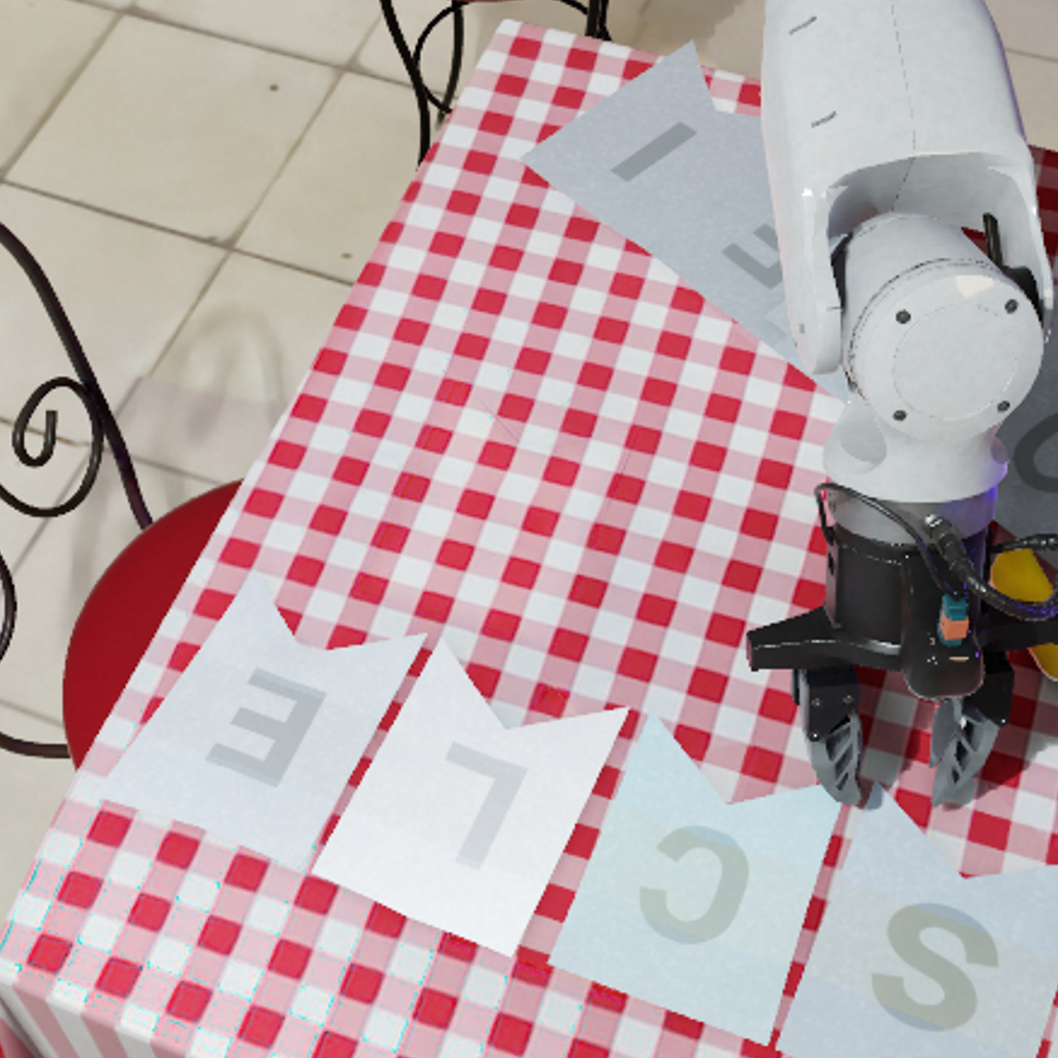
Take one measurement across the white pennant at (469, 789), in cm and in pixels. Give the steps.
Physical size ~ 11.6 cm
Endpoints: (379, 747), (570, 837)
Apparent size = sqrt((570 - 379)**2 + (837 - 747)**2) = 211 px
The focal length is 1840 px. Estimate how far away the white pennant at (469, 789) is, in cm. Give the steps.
Depth = focal length * physical size / apparent size = 1840 * 11.6 / 211 = 101.2 cm
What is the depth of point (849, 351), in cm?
78.6
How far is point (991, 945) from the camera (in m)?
0.922
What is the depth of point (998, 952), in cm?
92.0
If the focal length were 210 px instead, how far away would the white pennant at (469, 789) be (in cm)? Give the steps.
Depth = focal length * physical size / apparent size = 210 * 11.6 / 211 = 11.5 cm
